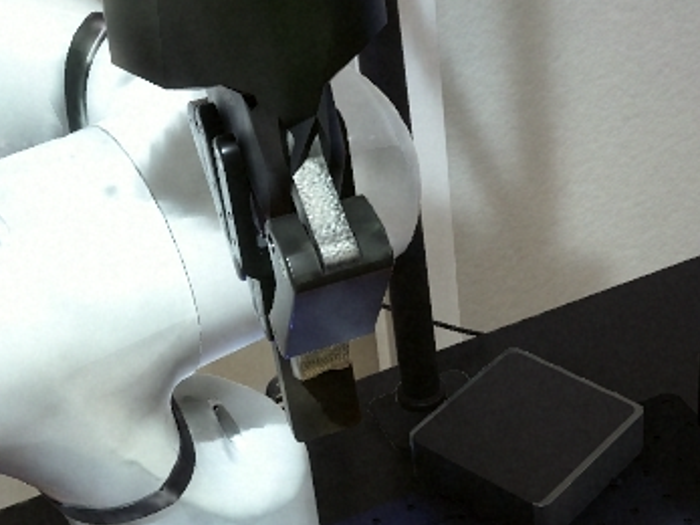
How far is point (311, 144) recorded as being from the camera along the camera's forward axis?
38.0cm

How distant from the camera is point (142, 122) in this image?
596mm

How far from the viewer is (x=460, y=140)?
170.1cm

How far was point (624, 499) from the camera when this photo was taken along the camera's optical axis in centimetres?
98.7

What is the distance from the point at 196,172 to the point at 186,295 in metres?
0.05

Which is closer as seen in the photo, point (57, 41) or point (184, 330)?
point (184, 330)

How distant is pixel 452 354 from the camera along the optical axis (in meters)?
1.15

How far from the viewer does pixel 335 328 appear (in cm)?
40.5

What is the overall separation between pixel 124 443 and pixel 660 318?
25.71 inches

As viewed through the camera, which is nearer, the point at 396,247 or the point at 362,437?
the point at 396,247

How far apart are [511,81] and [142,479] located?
3.765 ft

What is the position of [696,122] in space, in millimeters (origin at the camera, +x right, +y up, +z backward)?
(426, 172, -1825)

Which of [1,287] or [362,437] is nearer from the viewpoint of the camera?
[1,287]

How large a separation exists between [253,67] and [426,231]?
4.506ft

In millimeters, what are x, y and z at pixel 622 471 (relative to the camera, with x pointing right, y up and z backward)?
(184, -141, -1008)

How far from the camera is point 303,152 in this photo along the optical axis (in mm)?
378

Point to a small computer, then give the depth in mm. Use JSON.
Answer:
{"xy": [509, 471], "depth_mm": 965}

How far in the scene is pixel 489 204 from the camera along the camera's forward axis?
69.57 inches
